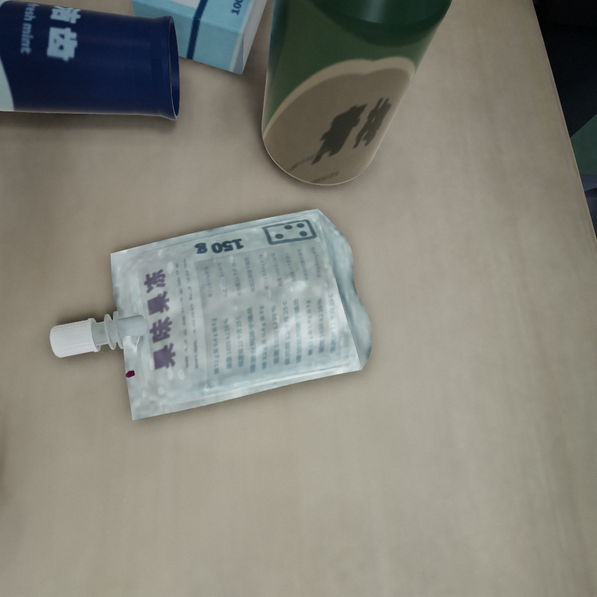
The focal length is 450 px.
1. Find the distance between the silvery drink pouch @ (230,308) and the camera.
Roughly 19.2 cm.
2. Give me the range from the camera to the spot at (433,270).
Roughly 24.1 cm.
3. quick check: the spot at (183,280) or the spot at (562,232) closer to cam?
The spot at (183,280).
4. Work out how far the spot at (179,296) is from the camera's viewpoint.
Roughly 19.4 cm.
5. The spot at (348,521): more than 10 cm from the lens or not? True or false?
True.
